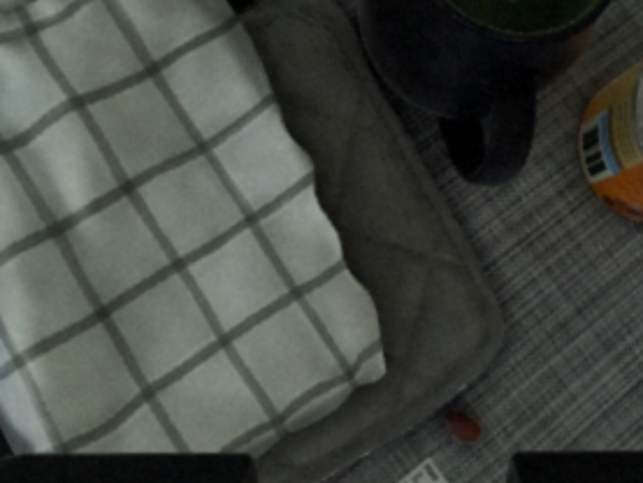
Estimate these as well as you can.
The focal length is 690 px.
> the depth at the surface at (607, 437)? Answer in a sentence.
The estimated depth of the surface at (607, 437) from the camera is 0.334 m.
> Depth estimate for the surface at (251, 3), please. Answer in a sentence.
From the lens, the surface at (251, 3) is about 0.349 m away.
> whats closer to the camera the surface at (84, 170) or the surface at (416, 110)
Answer in a sentence.
Of the surface at (84, 170) and the surface at (416, 110), the lower depth value goes to the surface at (84, 170).
> i need the depth for the white checked towel at (163, 240)
Answer in a sentence.
The camera sees the white checked towel at (163, 240) at a depth of 0.306 m.
> What's the depth to the surface at (414, 328)? Answer in a sentence.
The z-distance from the camera to the surface at (414, 328) is 0.326 m.
